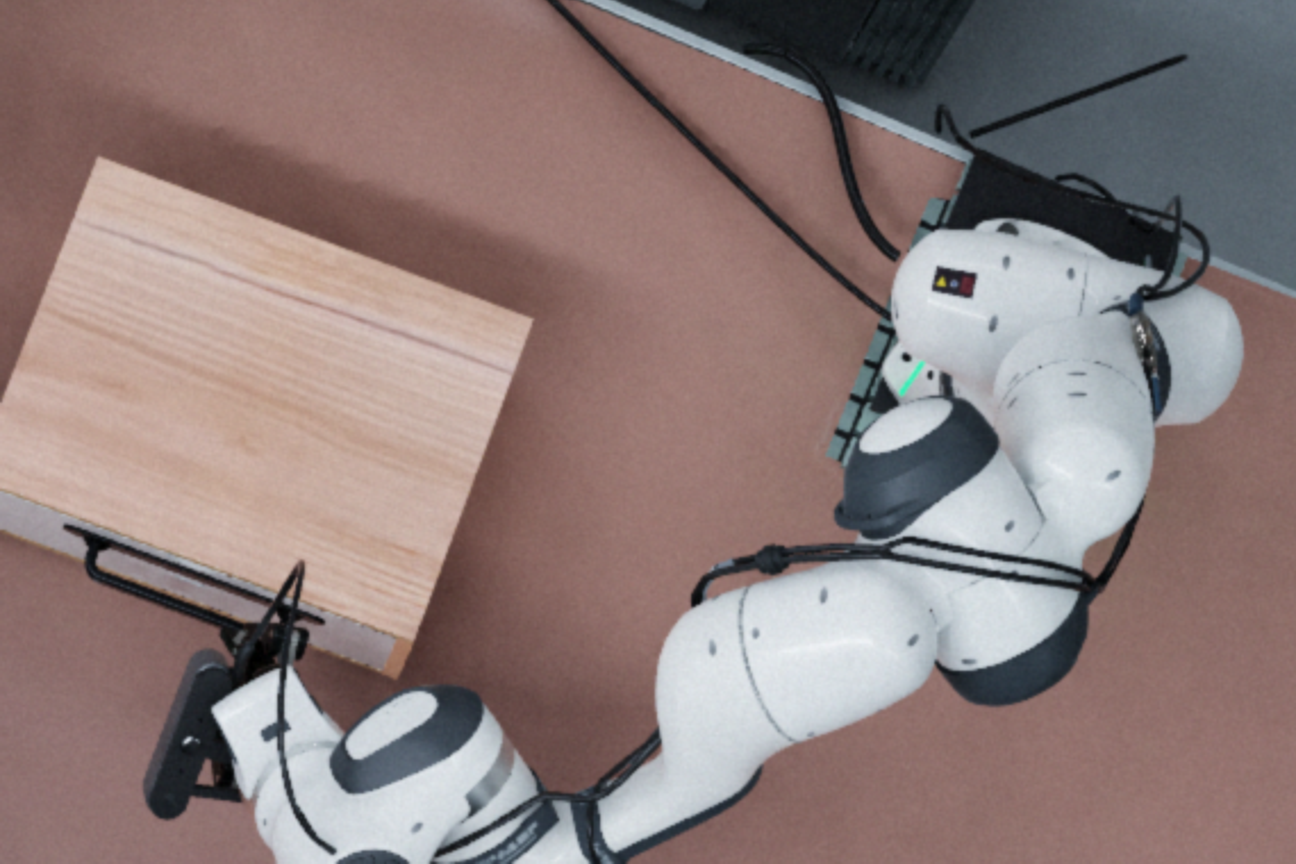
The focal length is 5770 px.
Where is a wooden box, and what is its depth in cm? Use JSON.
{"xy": [162, 349], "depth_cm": 423.7}
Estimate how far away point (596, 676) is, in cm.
443.6
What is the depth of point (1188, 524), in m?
4.514
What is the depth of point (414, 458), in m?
4.242
